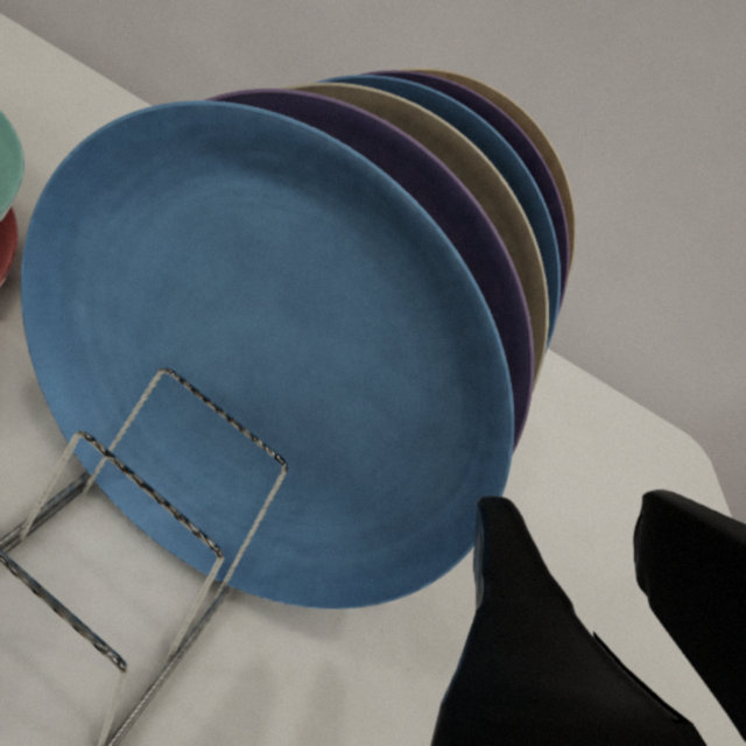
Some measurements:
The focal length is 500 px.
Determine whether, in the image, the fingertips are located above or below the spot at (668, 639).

Above

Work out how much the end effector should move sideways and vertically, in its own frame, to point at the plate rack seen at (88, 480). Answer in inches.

Left 7.0 in, then down 2.0 in

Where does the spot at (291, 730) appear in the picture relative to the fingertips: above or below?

Below

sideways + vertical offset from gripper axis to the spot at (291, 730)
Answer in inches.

Left 3.1 in, then down 5.9 in

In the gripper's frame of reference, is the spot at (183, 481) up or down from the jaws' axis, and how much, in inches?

Down 2.2 in

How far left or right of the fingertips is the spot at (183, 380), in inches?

Left 4.3 in

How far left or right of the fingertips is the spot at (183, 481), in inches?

Left 5.3 in

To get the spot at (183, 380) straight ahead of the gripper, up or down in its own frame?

Up

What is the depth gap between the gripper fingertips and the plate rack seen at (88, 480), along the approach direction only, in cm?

11.9 cm

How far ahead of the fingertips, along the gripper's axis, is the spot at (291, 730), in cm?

7.1 cm

